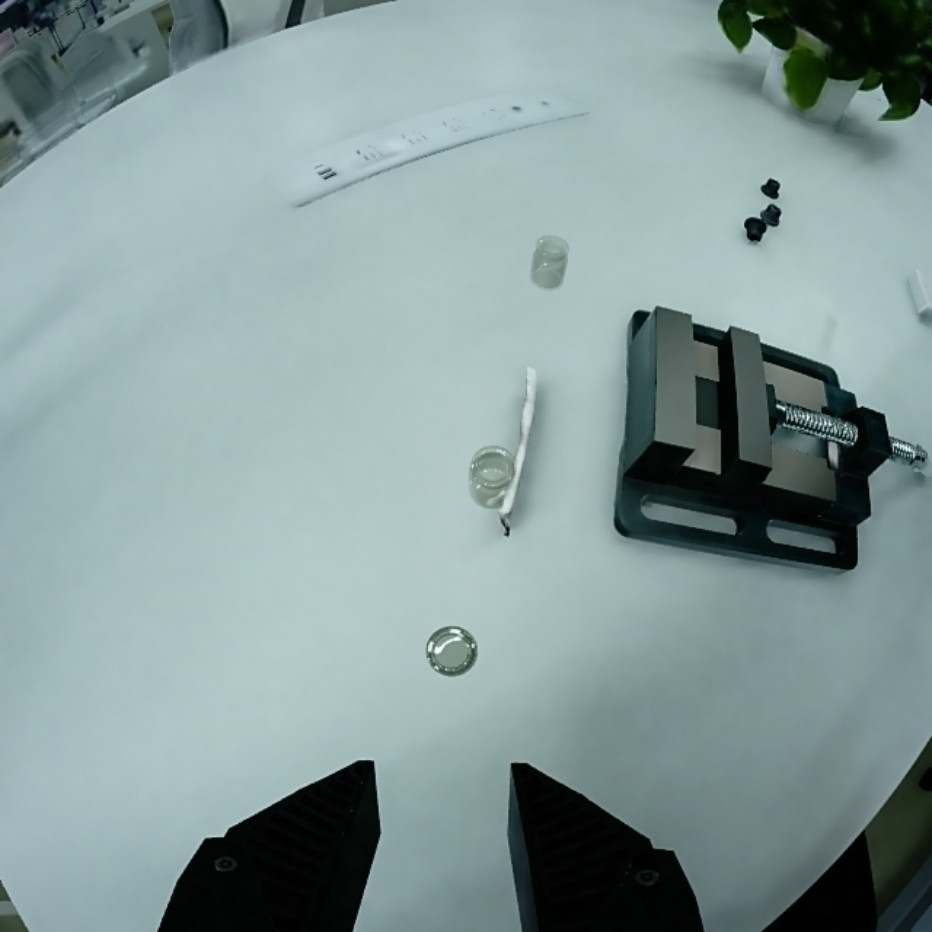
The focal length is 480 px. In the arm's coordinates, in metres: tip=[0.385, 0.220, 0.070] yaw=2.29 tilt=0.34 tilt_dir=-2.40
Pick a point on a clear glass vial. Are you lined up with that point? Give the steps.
Clear glass vial: at (501, 469)
Going straight down, the gripper lands at: (453, 743)
Offset right in the picture ≈ 0.023 m
Offset up in the picture ≈ 0.128 m
Picture right, in the arm's axes = (cos(yaw), sin(yaw)) = (cos(2.29), sin(2.29)) = (-0.659, 0.752)
Picture up, in the arm's axes = (-sin(yaw), cos(yaw)) = (-0.752, -0.659)
Move = offset right × picture right + offset up × picture up = 0.023 × (-0.659, 0.752) + 0.128 × (-0.752, -0.659) = (-0.111, -0.067) m
New position = tip + move = (0.385, 0.220) + (-0.111, -0.067) = (0.274, 0.153) m
Distance to move = √((-0.111)² + (-0.067)²) = 0.130 m
Lined up (within 0.02 m)? 0.130 ≥ 0.02, so no
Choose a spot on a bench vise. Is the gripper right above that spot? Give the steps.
Bench vise: at (672, 439)
Going straight down, the gripper lands at: (453, 743)
Offset right in the picture ≈ 0.094 m
Offset up in the picture ≈ 0.125 m
Picture right, in the arm's axes = (cos(yaw), sin(yaw)) = (cos(2.29), sin(2.29)) = (-0.659, 0.752)
Picture up, in the arm's axes = (-sin(yaw), cos(yaw)) = (-0.752, -0.659)
Move = offset right × picture right + offset up × picture up = 0.094 × (-0.659, 0.752) + 0.125 × (-0.752, -0.659) = (-0.156, -0.012) m
New position = tip + move = (0.385, 0.220) + (-0.156, -0.012) = (0.229, 0.208) m
Distance to move = √((-0.156)² + (-0.012)²) = 0.156 m
Lined up (within 0.02 m)? 0.156 ≥ 0.02, so no
